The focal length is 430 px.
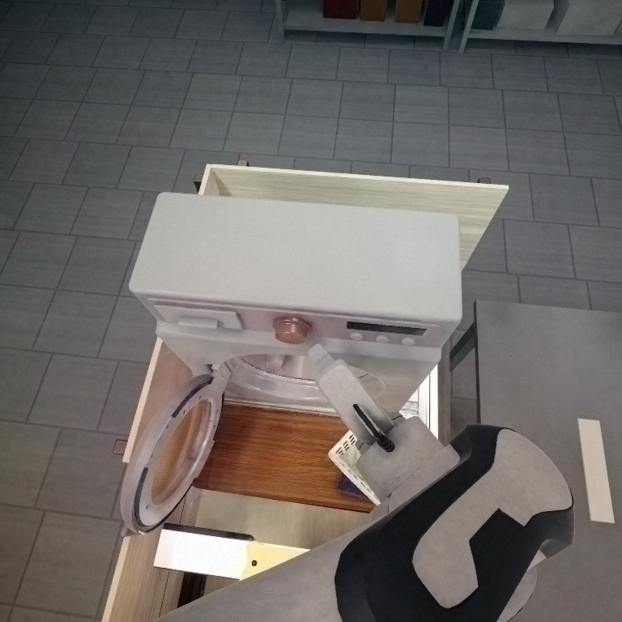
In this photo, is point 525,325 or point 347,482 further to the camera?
point 525,325

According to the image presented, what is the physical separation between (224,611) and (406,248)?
41.2cm

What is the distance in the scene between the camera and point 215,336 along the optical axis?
1.875 feet

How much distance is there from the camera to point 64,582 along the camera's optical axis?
1.545m

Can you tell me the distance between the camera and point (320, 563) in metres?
0.184

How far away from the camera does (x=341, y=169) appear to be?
2.286 meters

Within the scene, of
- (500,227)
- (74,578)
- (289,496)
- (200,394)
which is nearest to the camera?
(200,394)

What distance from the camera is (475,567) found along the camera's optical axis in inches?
7.94

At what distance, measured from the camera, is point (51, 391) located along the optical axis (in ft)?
6.029

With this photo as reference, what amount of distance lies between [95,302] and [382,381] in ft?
5.754

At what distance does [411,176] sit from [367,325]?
1.945 meters

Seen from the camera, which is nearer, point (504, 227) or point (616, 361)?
point (616, 361)

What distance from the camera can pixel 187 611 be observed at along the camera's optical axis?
171mm

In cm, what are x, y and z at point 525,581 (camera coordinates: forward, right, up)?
(36.8, 18.2, -23.0)

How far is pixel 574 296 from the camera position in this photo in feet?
6.371

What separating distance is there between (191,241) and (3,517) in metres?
1.748

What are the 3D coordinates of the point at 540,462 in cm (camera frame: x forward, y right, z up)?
(30.3, 16.1, -10.6)
